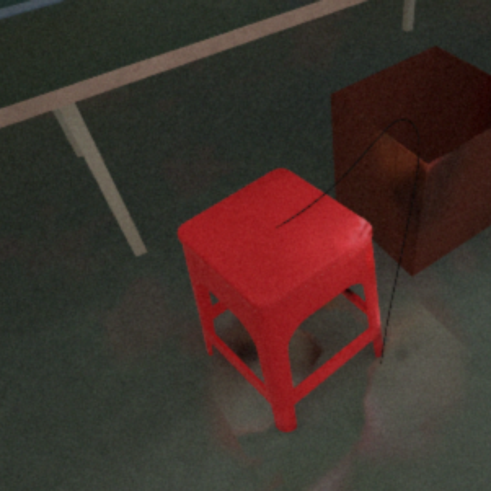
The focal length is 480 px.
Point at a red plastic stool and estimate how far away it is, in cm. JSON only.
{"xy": [216, 245], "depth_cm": 97.3}
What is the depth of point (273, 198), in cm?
105.0
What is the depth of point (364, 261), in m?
1.011
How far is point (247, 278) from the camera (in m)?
0.914
